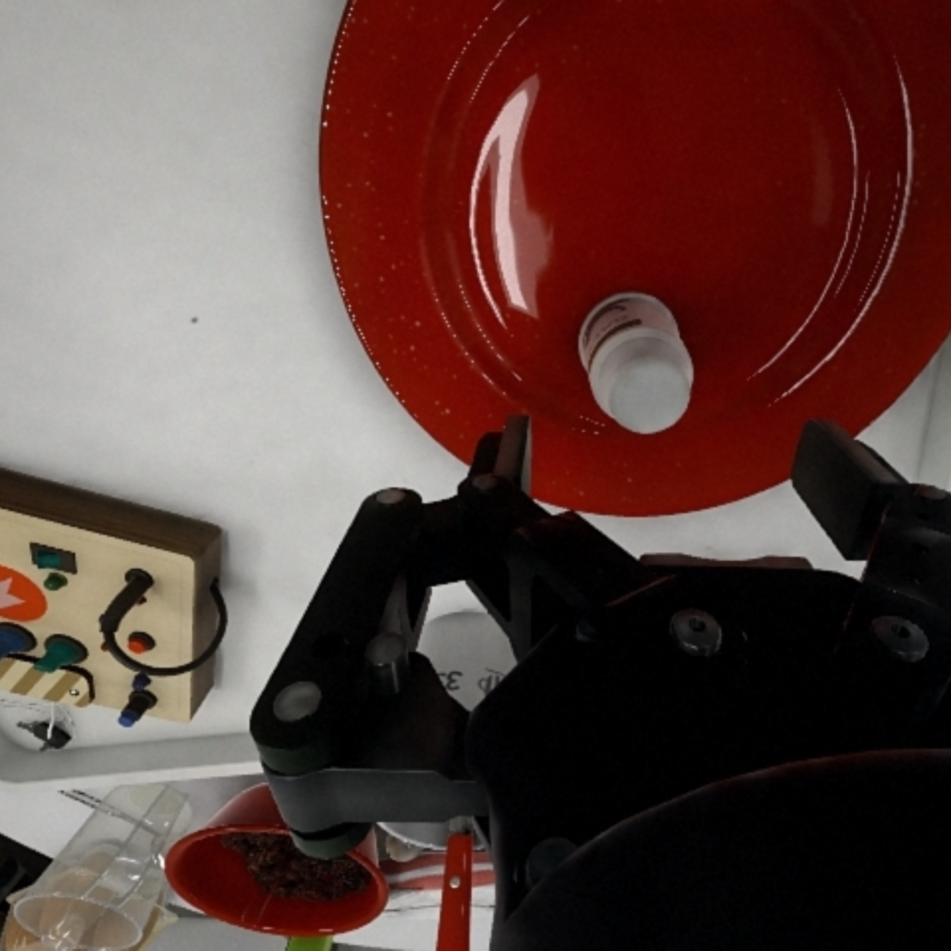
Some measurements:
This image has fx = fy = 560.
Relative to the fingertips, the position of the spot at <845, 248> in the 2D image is higher.
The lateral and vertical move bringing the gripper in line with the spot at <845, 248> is 8.9 cm to the right and 3.9 cm up.
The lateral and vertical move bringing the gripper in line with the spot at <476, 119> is 6.3 cm to the left and 8.5 cm up.
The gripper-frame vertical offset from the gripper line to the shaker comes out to 1.2 cm up.
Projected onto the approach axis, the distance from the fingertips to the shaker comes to 2.9 cm.
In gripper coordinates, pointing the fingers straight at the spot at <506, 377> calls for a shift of 5.4 cm to the left and 1.6 cm down.
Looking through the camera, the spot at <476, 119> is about 21.3 cm away.
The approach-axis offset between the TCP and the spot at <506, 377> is 9.3 cm.
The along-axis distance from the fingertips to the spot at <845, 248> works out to 9.8 cm.
